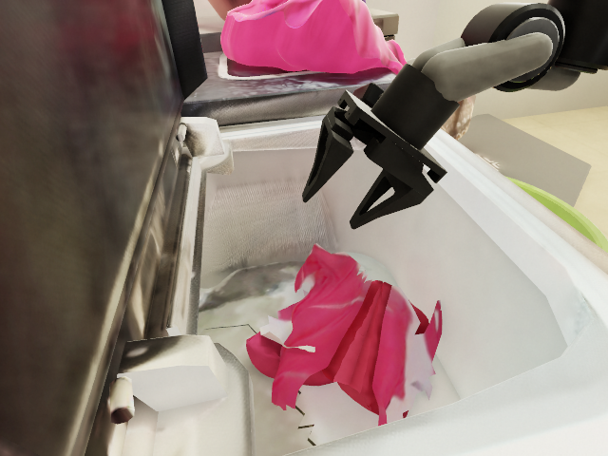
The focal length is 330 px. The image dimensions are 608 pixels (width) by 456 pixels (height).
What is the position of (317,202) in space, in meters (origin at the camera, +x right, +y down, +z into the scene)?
(0.023, -0.041, 0.542)

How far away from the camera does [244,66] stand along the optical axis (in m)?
0.550

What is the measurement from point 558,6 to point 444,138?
0.164m

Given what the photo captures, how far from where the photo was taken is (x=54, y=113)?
0.394 feet

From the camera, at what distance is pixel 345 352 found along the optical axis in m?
0.362

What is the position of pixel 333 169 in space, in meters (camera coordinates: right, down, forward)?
(0.026, -0.050, 0.283)

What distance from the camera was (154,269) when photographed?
0.234 meters

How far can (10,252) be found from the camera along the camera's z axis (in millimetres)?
90

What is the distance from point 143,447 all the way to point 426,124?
27.5 centimetres

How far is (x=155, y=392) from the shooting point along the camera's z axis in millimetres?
158

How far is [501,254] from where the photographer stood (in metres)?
0.306

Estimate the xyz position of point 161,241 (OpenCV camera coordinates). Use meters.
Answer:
(-0.112, 0.011, 0.262)

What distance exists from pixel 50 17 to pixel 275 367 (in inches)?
15.36

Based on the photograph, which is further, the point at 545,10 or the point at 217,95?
the point at 217,95

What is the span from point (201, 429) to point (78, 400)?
2.71 inches

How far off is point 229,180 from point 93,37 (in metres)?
0.328

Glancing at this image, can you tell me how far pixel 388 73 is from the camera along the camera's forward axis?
0.480 m

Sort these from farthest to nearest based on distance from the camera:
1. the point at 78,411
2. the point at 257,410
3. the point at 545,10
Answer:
the point at 257,410
the point at 545,10
the point at 78,411

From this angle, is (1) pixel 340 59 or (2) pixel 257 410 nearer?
(2) pixel 257 410

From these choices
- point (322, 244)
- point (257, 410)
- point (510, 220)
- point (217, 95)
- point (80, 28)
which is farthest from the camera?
point (322, 244)

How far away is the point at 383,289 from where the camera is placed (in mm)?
398

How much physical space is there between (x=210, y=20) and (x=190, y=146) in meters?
0.694

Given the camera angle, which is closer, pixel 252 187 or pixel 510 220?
pixel 510 220
